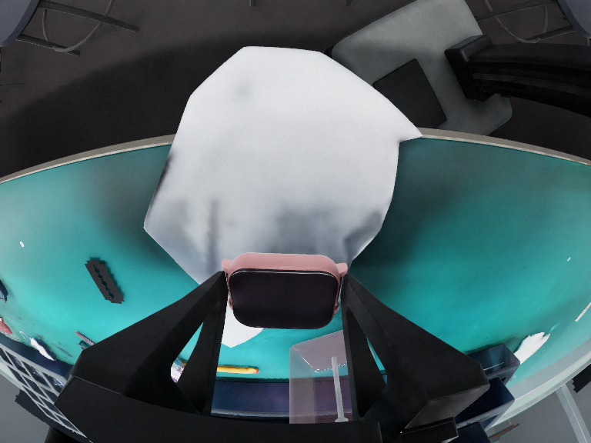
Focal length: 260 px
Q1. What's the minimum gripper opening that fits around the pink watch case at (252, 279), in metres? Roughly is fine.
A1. 0.05 m

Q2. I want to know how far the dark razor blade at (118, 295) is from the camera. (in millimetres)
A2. 160 mm

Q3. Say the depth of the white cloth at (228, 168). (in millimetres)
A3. 115 mm

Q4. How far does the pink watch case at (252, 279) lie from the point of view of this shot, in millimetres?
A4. 100 mm

